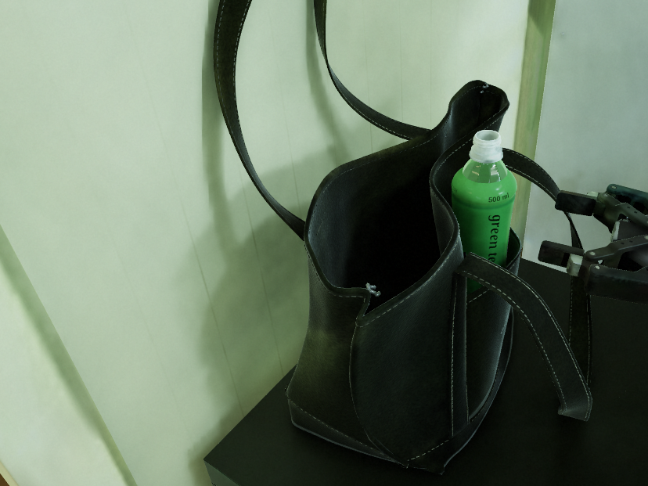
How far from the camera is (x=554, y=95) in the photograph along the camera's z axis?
1.216m

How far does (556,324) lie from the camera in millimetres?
548

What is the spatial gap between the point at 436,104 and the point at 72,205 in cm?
65.4

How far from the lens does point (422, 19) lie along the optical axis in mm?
879

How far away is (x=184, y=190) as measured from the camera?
0.619m

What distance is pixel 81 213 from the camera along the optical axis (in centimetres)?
53.2

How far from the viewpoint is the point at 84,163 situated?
0.519 m

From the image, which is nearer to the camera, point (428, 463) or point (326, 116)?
point (428, 463)

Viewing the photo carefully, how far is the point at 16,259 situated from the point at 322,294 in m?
0.247

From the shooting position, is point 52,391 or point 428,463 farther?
point 428,463

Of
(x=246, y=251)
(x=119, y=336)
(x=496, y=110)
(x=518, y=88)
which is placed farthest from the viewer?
(x=518, y=88)

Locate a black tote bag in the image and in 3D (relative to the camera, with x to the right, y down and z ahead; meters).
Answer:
(354, 384), at (0.029, 0.131, 0.559)

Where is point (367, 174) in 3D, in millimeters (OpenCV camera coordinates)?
(49, -76, 674)

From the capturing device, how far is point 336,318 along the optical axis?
0.535 meters

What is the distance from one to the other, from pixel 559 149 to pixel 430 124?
0.415m

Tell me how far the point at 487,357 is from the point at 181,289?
13.57 inches

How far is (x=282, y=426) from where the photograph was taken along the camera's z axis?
757mm

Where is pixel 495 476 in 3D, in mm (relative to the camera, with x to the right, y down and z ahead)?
(192, 262, 678)
